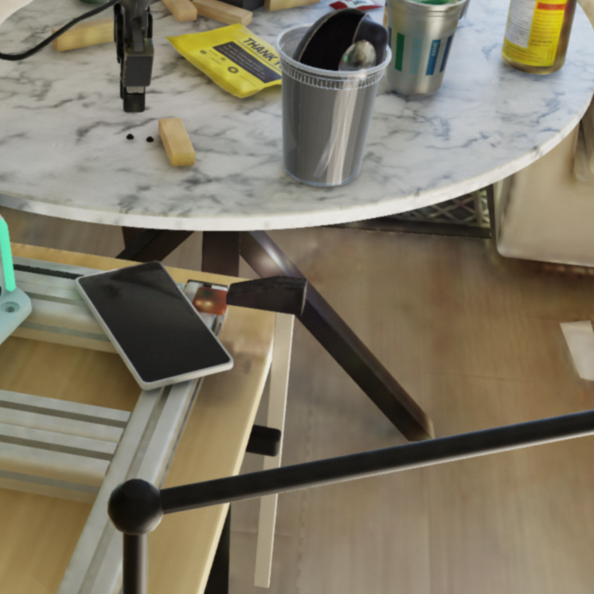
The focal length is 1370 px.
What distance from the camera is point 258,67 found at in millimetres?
1560

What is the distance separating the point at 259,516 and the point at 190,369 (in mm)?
271

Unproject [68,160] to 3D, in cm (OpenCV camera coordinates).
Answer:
(-23.1, -13.8, 138.8)

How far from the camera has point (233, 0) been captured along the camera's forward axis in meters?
1.70

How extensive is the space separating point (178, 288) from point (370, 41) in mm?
322

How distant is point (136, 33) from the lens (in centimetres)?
131.5

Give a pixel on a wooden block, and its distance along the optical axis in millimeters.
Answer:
(173, 134), 1417 millimeters

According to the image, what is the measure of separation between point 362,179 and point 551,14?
0.36 m

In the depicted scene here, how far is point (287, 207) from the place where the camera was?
4.416 ft

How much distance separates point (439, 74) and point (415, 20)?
8.0 cm

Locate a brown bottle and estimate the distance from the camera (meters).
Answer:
(536, 25), 1.595 meters

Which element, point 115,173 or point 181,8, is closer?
point 115,173

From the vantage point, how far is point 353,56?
51.12 inches

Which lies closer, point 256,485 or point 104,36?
point 256,485

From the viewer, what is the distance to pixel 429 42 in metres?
1.51

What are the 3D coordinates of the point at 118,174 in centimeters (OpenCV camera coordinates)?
(-17.9, -12.2, 137.2)

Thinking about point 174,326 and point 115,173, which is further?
point 115,173

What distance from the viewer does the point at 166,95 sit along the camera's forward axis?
151.9 centimetres

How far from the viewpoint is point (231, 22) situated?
5.515ft

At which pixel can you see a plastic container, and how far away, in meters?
(330, 141), 1.347 meters

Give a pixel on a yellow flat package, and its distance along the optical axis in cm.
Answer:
(252, 56), 157.9 cm

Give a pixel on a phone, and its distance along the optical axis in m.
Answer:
(142, 338), 1.135 m
